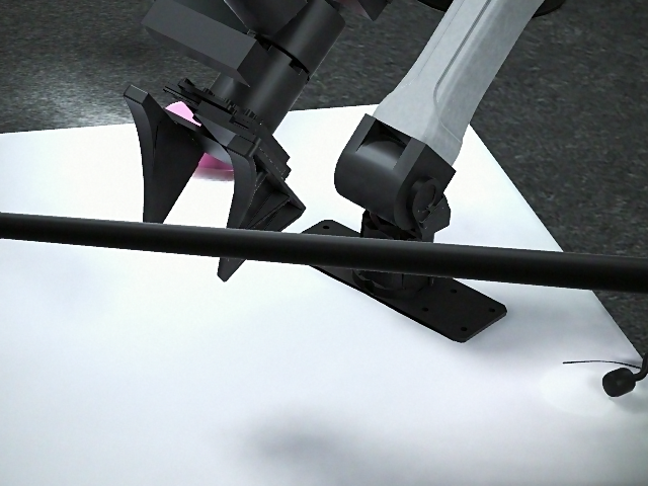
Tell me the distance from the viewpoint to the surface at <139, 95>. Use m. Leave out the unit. 1.44
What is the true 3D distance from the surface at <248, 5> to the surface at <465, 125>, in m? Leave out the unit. 0.31
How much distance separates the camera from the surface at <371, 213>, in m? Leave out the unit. 1.69
